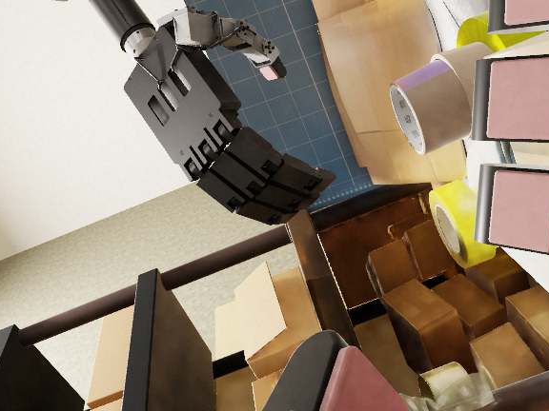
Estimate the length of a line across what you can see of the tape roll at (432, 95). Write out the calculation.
Physical size ≈ 8.2 cm
Opposite edges: (415, 70), (448, 144)
Size in the image = √((448 - 415)² + (144 - 70)²) = 81 px
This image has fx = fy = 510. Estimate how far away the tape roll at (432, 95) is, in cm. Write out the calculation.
Depth = focal length · physical size / size in the image = 510 · 8.2 / 81 = 51.6 cm
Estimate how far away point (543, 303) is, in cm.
69.2
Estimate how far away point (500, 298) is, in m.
0.78
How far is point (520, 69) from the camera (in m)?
0.15
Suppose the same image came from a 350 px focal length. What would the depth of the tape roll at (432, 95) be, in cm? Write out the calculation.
Depth = focal length · physical size / size in the image = 350 · 8.2 / 81 = 35.4 cm
